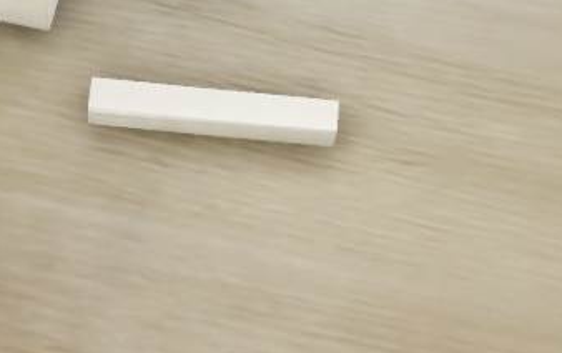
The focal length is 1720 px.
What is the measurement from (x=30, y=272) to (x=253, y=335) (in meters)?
0.063

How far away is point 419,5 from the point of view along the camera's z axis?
515 mm

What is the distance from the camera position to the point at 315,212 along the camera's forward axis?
483 millimetres

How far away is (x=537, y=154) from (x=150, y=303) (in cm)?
12.0

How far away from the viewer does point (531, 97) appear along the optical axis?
0.504 m

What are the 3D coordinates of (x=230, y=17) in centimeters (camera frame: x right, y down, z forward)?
(-1.5, -4.7, 50.8)

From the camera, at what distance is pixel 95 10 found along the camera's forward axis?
0.505 meters

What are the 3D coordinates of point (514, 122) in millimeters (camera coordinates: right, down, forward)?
(67, -16, 500)

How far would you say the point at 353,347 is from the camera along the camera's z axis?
0.467 metres

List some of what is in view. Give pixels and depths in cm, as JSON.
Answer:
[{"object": "wooden brick", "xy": [216, 122], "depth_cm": 48.2}]

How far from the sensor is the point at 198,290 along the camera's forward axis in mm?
470

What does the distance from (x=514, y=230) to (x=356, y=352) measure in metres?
0.058

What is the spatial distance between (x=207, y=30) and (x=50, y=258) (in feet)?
0.279

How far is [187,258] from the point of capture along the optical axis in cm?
47.4

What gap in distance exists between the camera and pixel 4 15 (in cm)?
49.7
